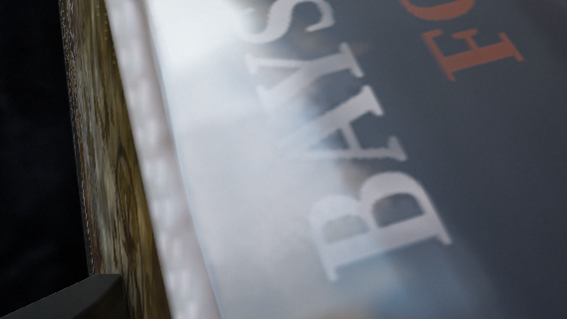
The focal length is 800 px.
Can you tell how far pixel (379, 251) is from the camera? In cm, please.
6.7

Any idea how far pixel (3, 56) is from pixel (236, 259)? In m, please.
0.262

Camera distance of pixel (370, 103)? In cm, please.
7.9

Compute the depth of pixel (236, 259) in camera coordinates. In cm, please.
6.8

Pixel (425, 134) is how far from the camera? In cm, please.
7.5

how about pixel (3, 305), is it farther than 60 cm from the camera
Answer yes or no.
No.

